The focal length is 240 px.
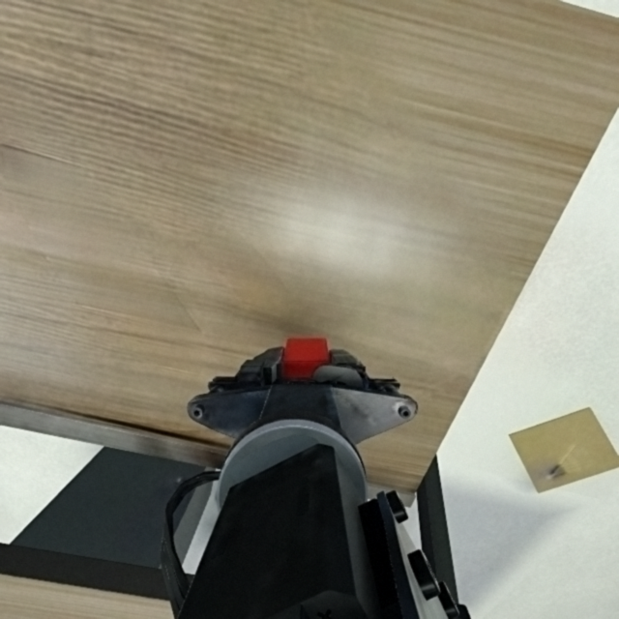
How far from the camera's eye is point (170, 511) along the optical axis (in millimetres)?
66

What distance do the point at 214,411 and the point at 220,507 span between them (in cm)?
5.0

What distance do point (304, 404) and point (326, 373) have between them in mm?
28

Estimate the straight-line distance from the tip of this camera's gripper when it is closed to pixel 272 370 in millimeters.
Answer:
50

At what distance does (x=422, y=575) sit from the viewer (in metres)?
0.037

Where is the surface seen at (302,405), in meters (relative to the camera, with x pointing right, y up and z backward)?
(-0.003, -0.036, -0.089)

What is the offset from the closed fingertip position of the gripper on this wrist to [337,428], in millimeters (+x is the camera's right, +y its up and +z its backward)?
(9, 6, 109)

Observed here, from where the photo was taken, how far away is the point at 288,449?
61 mm

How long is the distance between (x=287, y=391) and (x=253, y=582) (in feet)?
0.213

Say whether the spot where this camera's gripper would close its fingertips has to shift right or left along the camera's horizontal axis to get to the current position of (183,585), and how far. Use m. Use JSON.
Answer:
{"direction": "left", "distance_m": 0.026}

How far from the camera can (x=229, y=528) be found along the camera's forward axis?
0.048 metres

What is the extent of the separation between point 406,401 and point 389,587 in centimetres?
7.5

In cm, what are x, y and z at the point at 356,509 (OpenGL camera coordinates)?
(1.0, -4.3, -5.2)

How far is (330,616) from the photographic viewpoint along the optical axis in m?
0.031

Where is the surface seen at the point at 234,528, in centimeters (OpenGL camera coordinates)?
(-1.5, -4.4, -4.8)

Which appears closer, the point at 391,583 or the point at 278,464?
the point at 391,583

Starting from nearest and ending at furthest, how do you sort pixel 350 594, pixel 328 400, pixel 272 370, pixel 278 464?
pixel 350 594 < pixel 278 464 < pixel 328 400 < pixel 272 370

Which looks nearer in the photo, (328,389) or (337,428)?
(337,428)

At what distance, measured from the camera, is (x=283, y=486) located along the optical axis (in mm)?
52

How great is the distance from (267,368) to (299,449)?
6.7 cm

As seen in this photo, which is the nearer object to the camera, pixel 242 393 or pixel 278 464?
pixel 278 464

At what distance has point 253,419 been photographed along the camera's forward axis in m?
0.107

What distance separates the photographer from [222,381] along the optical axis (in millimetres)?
129

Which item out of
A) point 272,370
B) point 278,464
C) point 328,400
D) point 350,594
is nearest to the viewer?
point 350,594

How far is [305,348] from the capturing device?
6.32 inches
